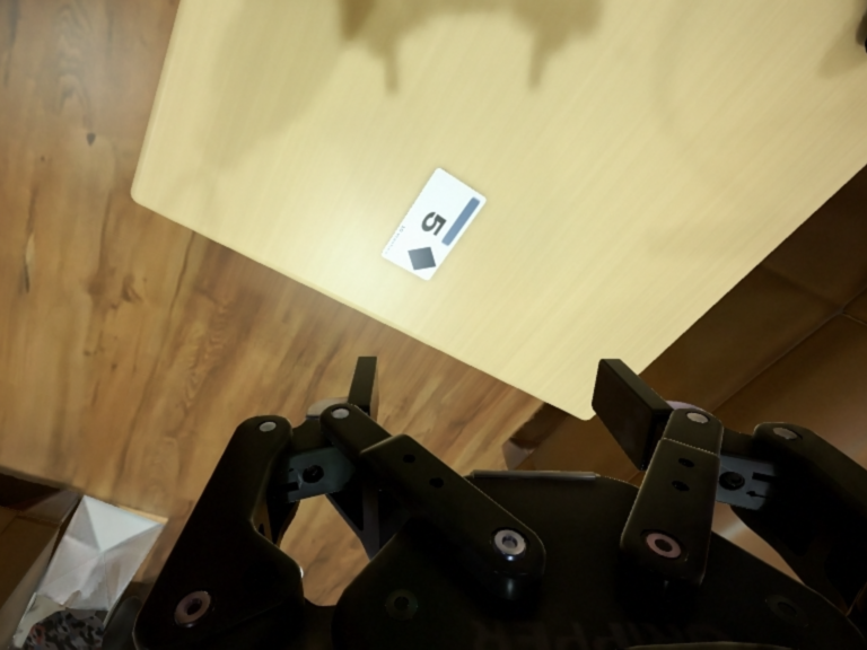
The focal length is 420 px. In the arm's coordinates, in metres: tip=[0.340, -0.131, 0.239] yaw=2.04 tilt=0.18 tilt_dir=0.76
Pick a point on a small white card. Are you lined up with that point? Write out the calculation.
Small white card: at (431, 227)
Going straight down, the gripper lands at: (433, 220)
Offset right in the image: about -0.002 m
Offset up in the image: about -0.006 m
Image right, in the arm's axes = (cos(yaw), sin(yaw)) = (cos(2.04), sin(2.04)) = (-0.452, 0.892)
Image up, in the arm's axes = (-sin(yaw), cos(yaw)) = (-0.892, -0.452)
Move = offset right * image right + offset up * image up = -0.002 * (-0.452, 0.892) + (-0.006) * (-0.892, -0.452) = (0.006, 0.001) m
Goal = tip + move = (0.340, -0.131) + (0.006, 0.001) = (0.346, -0.130) m
Length of the move = sqrt(0.006^2 + 0.001^2) = 0.006 m
Lined up (within 0.02 m)? 0.006 < 0.02, so yes
